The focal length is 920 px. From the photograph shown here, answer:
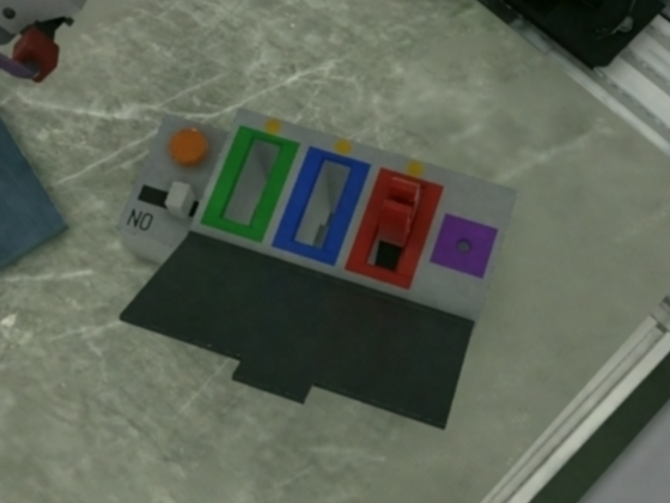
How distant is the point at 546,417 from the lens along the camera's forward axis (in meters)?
0.633

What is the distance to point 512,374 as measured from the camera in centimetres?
64.3

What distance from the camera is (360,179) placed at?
23.09 inches

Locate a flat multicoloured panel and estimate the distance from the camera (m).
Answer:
[308,278], 0.558 m

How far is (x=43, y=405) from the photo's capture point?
0.647m

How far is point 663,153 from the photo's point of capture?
69.4cm

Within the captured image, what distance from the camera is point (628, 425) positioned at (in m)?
1.377

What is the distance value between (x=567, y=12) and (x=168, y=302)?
0.394m

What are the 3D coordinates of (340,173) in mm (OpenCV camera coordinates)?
(3, -51, 606)

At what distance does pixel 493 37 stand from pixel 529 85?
5.0cm

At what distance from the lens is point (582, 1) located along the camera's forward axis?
2.341 ft

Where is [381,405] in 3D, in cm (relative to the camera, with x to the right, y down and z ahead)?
(2.4, 8.0, 47.7)

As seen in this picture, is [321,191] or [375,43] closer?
[321,191]

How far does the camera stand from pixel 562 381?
2.102ft

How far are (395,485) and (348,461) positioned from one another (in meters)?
0.035

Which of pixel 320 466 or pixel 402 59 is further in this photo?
pixel 402 59

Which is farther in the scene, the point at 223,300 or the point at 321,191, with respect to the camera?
the point at 321,191

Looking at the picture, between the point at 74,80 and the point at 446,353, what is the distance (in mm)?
392
